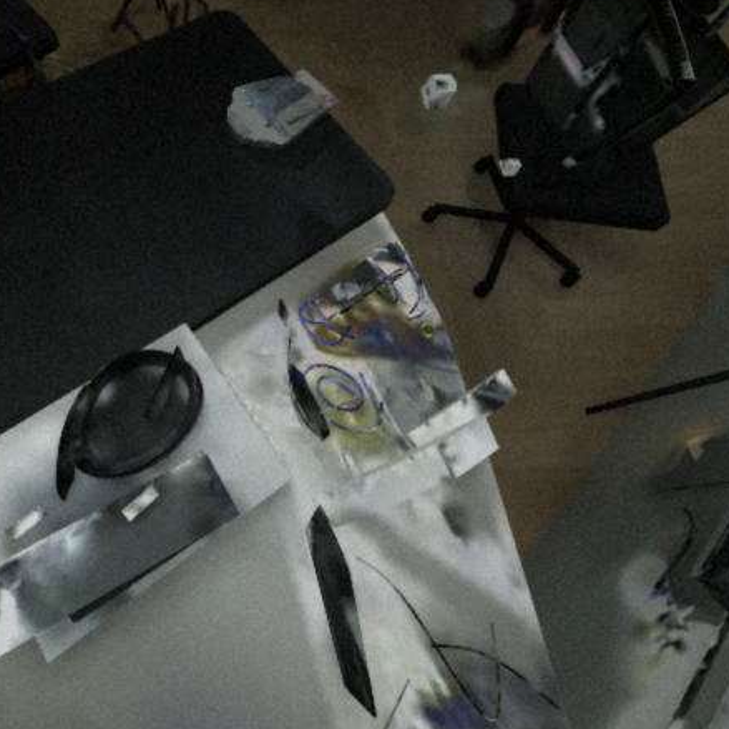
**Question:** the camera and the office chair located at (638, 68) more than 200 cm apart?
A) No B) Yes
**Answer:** A

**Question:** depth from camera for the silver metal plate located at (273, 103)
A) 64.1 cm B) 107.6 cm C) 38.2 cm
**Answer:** B

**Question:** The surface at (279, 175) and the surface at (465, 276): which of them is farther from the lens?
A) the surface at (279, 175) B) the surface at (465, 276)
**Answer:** B

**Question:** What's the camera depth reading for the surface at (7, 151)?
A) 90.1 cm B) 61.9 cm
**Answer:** A

